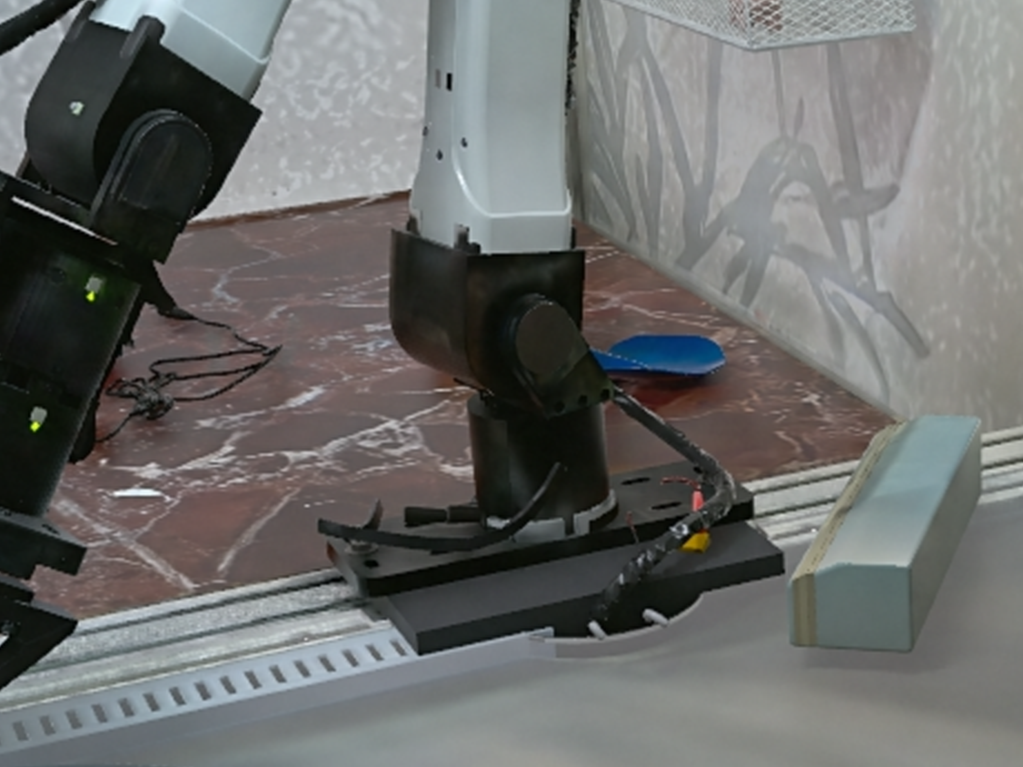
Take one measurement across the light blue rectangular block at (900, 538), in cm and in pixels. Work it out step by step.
Real span ≈ 6.2 cm
Edges: (831, 508), (951, 560)
Span in the image = sqrt((951 - 831)^2 + (560 - 508)^2) = 131 px
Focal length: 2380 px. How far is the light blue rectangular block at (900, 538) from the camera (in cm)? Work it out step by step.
Distance from the camera = focal length * real span / span in the image = 2380 * 6.2 / 131 = 112.6 cm
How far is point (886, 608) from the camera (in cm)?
104.0
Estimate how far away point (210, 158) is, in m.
0.935
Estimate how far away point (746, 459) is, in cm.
128.1
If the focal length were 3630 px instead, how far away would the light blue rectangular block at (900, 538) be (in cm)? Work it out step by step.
Distance from the camera = focal length * real span / span in the image = 3630 * 6.2 / 131 = 171.8 cm
